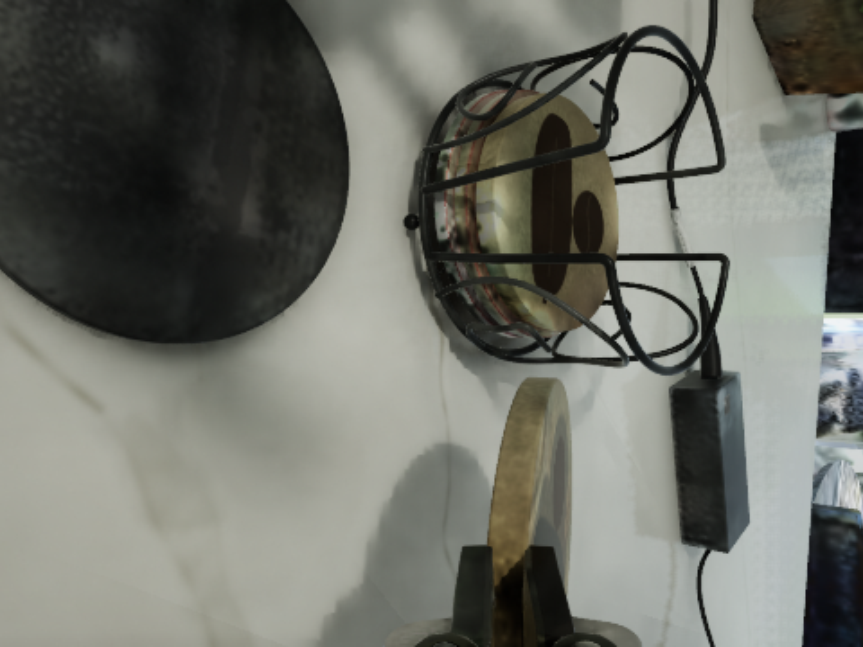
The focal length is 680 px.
Horizontally, the wire basket near x=608, y=97 is offset from the gripper to the right.
Horizontally, the black power adapter near x=723, y=462 is offset from the gripper to the right.
The TCP, moving up or down in the tool frame to center on the wire basket near x=608, y=97, needs to go 12.0 cm up.
The forward offset of the black power adapter near x=723, y=462 from the gripper's fingertips along the approach axis is 26.9 cm.
